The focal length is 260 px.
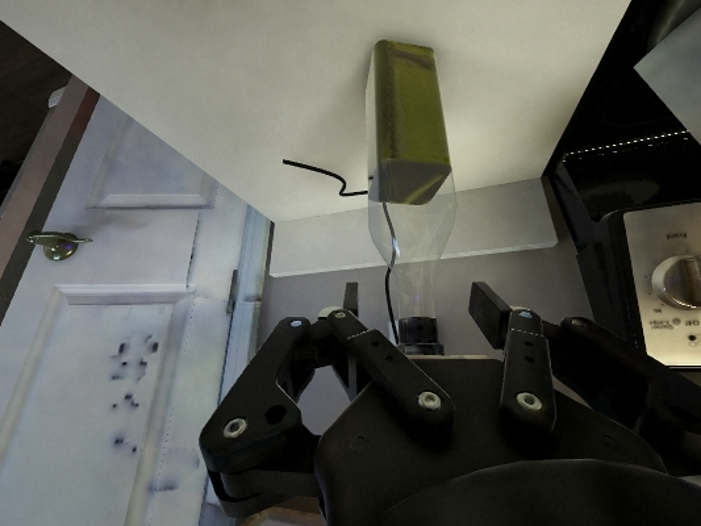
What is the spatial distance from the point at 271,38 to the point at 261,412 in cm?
28.5

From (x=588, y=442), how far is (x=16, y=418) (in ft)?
2.726

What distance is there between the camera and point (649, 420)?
0.218 ft

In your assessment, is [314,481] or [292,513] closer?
[314,481]

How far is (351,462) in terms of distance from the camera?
60mm

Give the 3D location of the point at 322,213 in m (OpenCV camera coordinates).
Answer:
(-0.050, -0.096, 0.511)

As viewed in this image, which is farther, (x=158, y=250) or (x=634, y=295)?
(x=158, y=250)

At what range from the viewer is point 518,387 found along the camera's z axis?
0.227ft

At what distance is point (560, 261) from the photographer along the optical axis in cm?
37.2

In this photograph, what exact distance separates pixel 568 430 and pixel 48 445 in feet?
2.515

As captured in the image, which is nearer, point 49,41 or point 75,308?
point 49,41

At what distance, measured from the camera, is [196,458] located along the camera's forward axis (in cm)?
46.8

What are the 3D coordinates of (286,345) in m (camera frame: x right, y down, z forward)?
(-0.023, 0.030, 0.098)

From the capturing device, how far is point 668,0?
185 mm

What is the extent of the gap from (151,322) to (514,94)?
0.702m

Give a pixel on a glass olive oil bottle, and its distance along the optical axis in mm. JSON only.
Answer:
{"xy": [408, 165], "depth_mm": 181}

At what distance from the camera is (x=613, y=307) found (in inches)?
10.52

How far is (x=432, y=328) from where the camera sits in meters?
0.162
